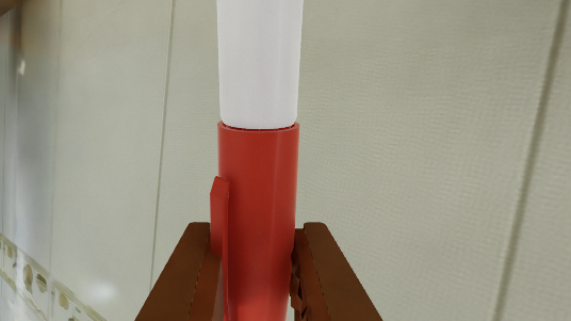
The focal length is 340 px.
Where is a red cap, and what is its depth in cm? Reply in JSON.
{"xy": [255, 294], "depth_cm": 6.0}
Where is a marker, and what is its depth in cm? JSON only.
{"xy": [268, 82], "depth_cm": 4.6}
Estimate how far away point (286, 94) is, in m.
0.05
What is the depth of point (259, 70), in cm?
4.5
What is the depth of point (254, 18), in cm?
4.3
